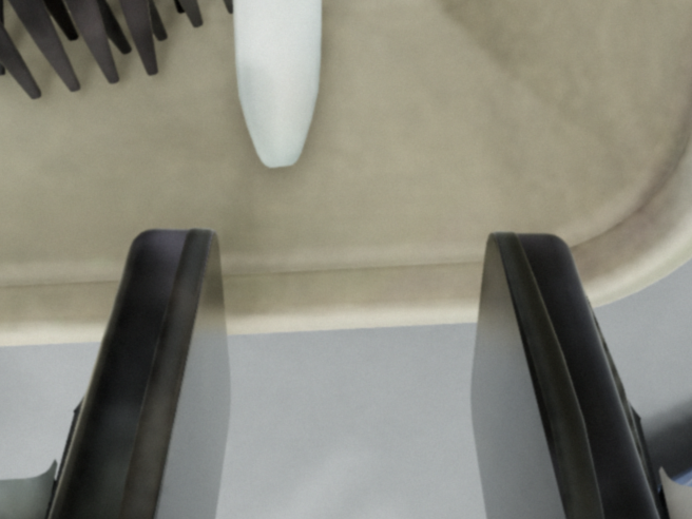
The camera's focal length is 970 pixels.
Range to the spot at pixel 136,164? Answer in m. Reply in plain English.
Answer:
Looks like 0.139m.
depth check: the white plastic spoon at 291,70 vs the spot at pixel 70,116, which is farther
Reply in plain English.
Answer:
It's the spot at pixel 70,116.
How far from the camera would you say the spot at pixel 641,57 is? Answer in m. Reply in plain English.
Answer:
It's roughly 0.120m from the lens.
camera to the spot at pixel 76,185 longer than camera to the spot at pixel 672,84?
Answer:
Yep
